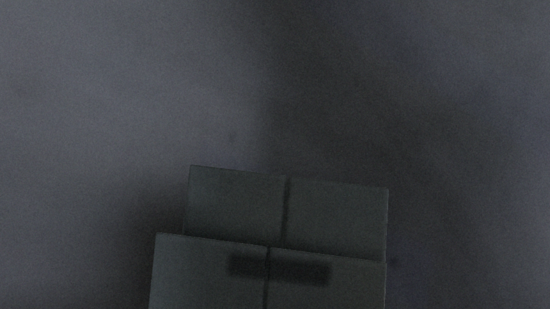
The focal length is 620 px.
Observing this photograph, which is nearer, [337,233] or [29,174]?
[337,233]

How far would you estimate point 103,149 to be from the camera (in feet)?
0.576

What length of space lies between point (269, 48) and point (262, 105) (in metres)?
0.017

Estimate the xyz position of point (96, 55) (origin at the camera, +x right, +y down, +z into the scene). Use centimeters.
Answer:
(-5.0, -2.8, 18.0)

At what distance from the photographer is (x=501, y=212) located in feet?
0.550

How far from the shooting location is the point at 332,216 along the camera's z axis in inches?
3.79

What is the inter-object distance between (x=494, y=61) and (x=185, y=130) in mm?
90

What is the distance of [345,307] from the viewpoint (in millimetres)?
82

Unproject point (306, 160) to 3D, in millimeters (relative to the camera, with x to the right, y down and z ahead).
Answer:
(9, 2, 173)

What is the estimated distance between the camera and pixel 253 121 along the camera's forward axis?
0.175m

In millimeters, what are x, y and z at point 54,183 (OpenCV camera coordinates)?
(-60, 8, 174)

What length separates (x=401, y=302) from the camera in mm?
165

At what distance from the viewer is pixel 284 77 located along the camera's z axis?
0.177m

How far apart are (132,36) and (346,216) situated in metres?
0.108

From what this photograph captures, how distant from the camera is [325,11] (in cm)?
18.0

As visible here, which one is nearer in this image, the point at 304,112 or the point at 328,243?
the point at 328,243

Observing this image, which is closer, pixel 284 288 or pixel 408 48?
pixel 284 288

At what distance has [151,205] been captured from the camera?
0.565ft

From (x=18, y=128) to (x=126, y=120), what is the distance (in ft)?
0.098

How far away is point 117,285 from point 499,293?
0.103 m

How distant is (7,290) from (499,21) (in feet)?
0.511
